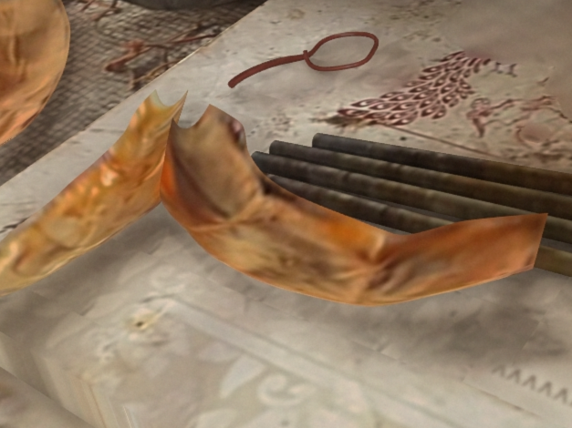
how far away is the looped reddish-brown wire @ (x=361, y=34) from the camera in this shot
24.2 cm
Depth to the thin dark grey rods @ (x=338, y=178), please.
19.4 cm
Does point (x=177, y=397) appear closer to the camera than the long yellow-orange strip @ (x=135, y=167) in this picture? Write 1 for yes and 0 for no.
1
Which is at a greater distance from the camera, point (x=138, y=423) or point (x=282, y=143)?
point (x=282, y=143)
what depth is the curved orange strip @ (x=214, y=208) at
19.5 cm
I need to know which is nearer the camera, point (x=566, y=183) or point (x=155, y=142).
point (x=566, y=183)
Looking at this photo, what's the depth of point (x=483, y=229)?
16.9 cm
